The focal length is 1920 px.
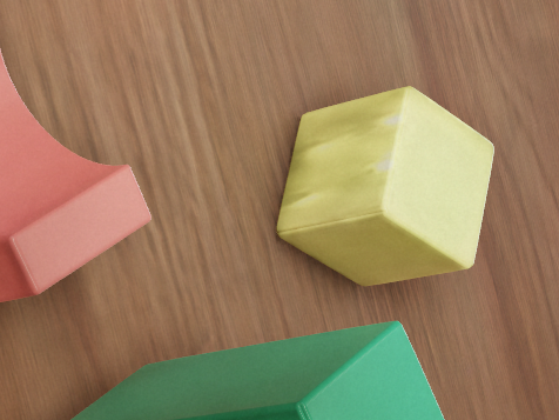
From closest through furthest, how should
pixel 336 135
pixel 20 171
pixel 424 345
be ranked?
1. pixel 20 171
2. pixel 336 135
3. pixel 424 345

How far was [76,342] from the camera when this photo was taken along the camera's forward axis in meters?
0.348

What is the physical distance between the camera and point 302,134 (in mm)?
394

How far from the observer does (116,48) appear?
1.199 feet

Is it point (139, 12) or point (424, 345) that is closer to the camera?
point (139, 12)

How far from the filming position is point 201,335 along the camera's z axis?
37.0 cm

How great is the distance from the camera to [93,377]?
1.146 feet

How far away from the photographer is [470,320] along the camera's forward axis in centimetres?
42.9

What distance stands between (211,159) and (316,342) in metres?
0.084

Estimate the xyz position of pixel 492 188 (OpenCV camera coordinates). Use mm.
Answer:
(49, -5, 442)

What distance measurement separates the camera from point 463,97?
0.439 m

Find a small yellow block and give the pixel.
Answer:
[399,199]

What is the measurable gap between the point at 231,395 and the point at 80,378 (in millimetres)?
60

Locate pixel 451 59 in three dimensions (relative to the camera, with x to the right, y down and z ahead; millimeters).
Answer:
(39, -34, 438)

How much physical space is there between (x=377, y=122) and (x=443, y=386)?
70 mm

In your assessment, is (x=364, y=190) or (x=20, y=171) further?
(x=364, y=190)

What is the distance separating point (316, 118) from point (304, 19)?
0.024m

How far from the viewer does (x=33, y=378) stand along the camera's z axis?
0.340 metres
